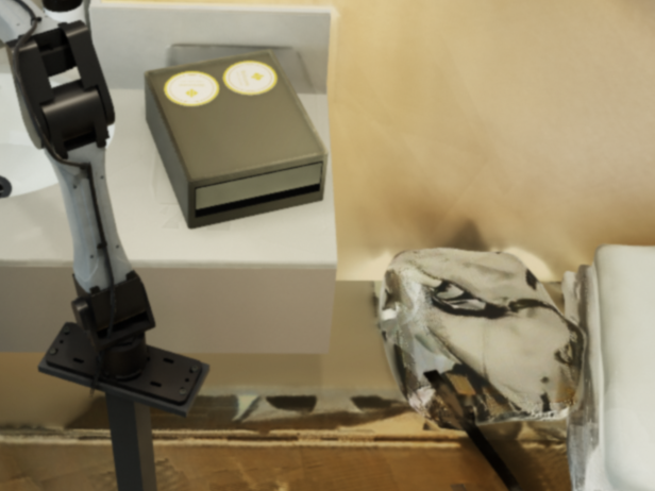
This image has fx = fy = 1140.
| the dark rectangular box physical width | 0.7 feet. |
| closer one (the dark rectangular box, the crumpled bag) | The dark rectangular box. |
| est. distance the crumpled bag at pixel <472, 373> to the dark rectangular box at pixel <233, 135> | 2.0 feet. |
